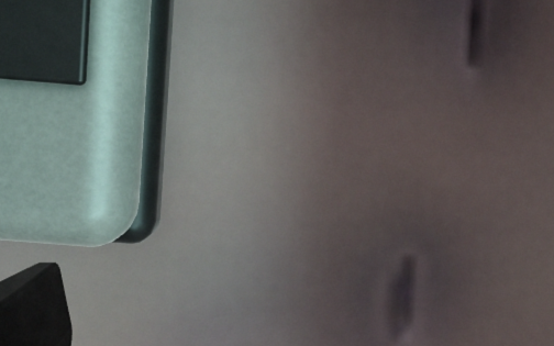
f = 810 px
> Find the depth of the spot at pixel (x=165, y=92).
0.778 metres.
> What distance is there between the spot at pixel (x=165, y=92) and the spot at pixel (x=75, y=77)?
0.131 metres.
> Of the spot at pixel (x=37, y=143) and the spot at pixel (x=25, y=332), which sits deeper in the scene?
The spot at pixel (x=37, y=143).
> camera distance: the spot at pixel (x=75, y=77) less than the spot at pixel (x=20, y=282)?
Nope.
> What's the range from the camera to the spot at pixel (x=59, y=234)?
0.686 metres.
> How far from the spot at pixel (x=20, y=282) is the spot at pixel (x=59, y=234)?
0.599 metres.
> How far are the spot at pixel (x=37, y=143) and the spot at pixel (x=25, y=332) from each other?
0.589 metres.
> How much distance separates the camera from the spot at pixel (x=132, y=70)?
0.684 metres.
